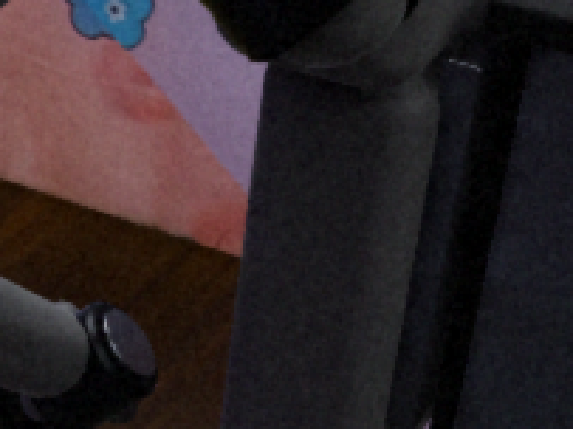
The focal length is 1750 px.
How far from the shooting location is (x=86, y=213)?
5.426 ft

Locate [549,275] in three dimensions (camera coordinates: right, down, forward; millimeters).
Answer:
(135, 31, 900)

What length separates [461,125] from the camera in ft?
2.88

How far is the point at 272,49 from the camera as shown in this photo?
74.8 cm

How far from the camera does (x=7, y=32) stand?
1.63 metres

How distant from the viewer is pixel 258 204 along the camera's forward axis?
91.4cm

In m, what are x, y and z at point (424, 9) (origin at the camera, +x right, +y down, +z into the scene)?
(0.066, -0.097, 0.834)

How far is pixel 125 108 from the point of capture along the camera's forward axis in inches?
63.66

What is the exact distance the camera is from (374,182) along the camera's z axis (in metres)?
0.88

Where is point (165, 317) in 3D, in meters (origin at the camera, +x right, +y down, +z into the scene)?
(-0.105, 0.089, 1.503)

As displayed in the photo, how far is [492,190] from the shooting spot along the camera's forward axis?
90.4 centimetres

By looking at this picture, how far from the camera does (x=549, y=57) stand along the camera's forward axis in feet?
2.80
